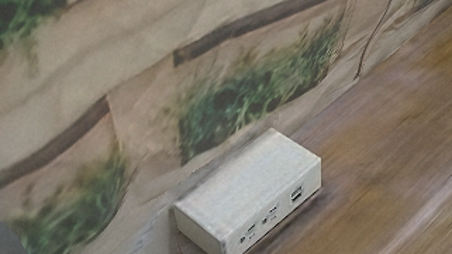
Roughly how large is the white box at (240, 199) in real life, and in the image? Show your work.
True span ~ 14.7 cm
Endpoints: (192, 241), (303, 146)
Span in the image = sqrt((303 - 192)**2 + (241 - 146)**2) = 146 px
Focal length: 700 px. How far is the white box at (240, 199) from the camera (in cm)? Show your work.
Distance = focal length * true span / span in the image = 700 * 14.7 / 146 = 70.5 cm
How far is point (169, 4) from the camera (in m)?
0.528
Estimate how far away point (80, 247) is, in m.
0.585
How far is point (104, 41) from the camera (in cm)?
50.0
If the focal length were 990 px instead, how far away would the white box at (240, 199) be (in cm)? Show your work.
Distance = focal length * true span / span in the image = 990 * 14.7 / 146 = 99.7 cm
